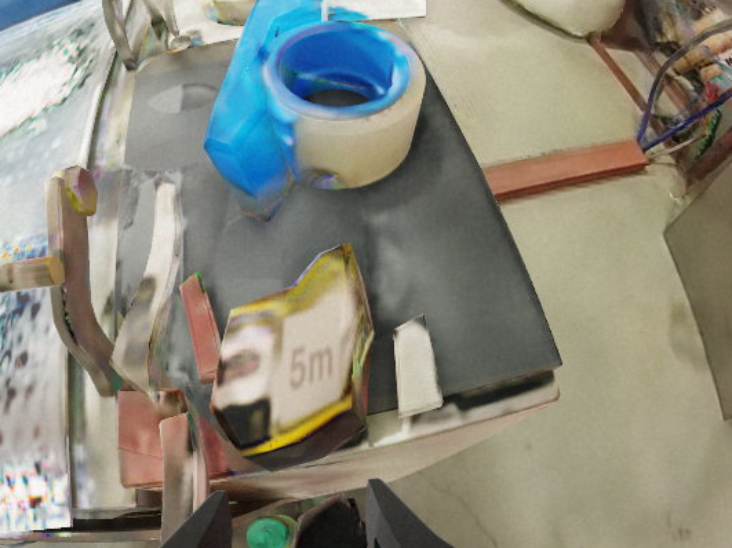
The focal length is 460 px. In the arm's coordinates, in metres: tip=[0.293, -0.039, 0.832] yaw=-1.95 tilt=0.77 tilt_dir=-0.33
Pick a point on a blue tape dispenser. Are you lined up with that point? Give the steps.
Blue tape dispenser: at (246, 125)
Spot straight below the gripper: (327, 495)
Offset right in the picture ≈ -0.027 m
Offset up in the picture ≈ 0.170 m
Picture right, in the arm's axes = (cos(yaw), sin(yaw)) = (cos(-1.95), sin(-1.95)) = (-0.370, -0.929)
Picture up, in the arm's axes = (-sin(yaw), cos(yaw)) = (0.929, -0.370)
Move = offset right × picture right + offset up × picture up = -0.027 × (-0.370, -0.929) + 0.170 × (0.929, -0.370) = (0.168, -0.038) m
New position = tip + move = (0.293, -0.039) + (0.168, -0.038) = (0.461, -0.077) m
Length of the move = √(0.168² + (-0.038)²) = 0.172 m
Lined up (within 0.02 m)? 0.172 ≥ 0.02, so no
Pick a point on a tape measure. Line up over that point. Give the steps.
Tape measure: at (317, 358)
Spot straight below the gripper: (327, 495)
Offset right in the picture ≈ 0.005 m, after correcting for the viewing angle (in raw pixels, the point is left of the landing spot)
Offset up in the picture ≈ 0.056 m
Picture right, in the arm's axes = (cos(yaw), sin(yaw)) = (cos(-1.95), sin(-1.95)) = (-0.370, -0.929)
Picture up, in the arm's axes = (-sin(yaw), cos(yaw)) = (0.929, -0.370)
Move = offset right × picture right + offset up × picture up = 0.005 × (-0.370, -0.929) + 0.056 × (0.929, -0.370) = (0.050, -0.025) m
New position = tip + move = (0.293, -0.039) + (0.050, -0.025) = (0.343, -0.064) m
Length of the move = √(0.050² + (-0.025)²) = 0.056 m
Lined up before the move (within 0.02 m)? 0.056 ≥ 0.02, so no
